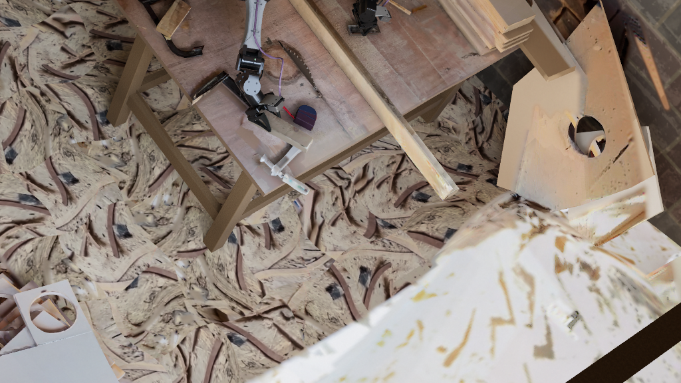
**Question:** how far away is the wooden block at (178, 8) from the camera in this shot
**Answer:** ~446 centimeters

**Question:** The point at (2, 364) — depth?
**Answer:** ~406 centimeters

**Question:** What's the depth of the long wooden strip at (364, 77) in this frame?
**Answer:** ~455 centimeters

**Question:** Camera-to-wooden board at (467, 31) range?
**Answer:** ~492 centimeters

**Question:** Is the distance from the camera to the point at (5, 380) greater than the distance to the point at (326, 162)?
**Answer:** No

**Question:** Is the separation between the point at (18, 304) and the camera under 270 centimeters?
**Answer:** No

